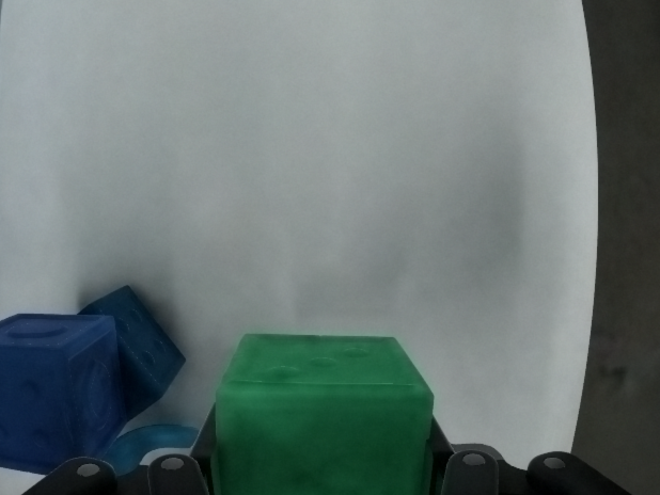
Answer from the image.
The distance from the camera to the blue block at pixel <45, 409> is 13.8 centimeters.
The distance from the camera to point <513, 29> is 24.5 centimeters.
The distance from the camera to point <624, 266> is 105.9 centimeters.
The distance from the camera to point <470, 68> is 24.5 centimeters.
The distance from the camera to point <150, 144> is 23.5 centimeters.
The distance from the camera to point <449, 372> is 26.0 centimeters.
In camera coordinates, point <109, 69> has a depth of 22.9 centimeters.
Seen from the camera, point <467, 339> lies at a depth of 25.9 centimeters.
